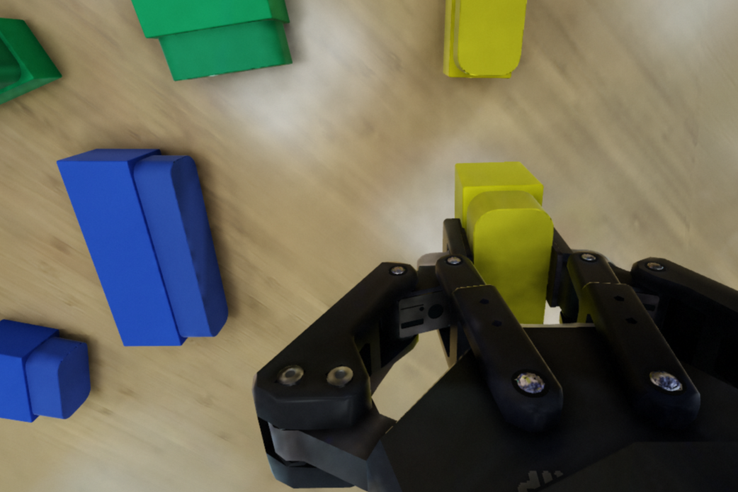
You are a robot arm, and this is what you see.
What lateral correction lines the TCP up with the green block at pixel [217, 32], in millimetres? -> The horizontal offset in the image from the tool tip to the green block at pixel [217, 32] is 132 millimetres left.
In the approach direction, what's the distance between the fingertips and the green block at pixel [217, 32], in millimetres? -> The forward offset of the green block at pixel [217, 32] from the gripper's fingertips along the gripper's axis is 57 millimetres.
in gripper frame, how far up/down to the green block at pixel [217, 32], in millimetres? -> For the arm to point straight at the green block at pixel [217, 32], its up/down shift in the gripper frame is 85 millimetres up.
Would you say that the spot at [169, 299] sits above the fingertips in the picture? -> No.
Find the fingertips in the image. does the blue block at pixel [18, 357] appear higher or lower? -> In the image, the blue block at pixel [18, 357] appears lower than the fingertips.
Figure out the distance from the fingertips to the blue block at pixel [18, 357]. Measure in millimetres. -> The blue block at pixel [18, 357] lies roughly 330 millimetres from the fingertips.
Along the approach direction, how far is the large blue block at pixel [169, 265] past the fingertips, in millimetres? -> The forward distance from the fingertips along the gripper's axis to the large blue block at pixel [169, 265] is 57 millimetres.
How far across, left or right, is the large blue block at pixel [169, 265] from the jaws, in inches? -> Lining my fingers up with the large blue block at pixel [169, 265] takes a sideways move of 7.4 inches left.
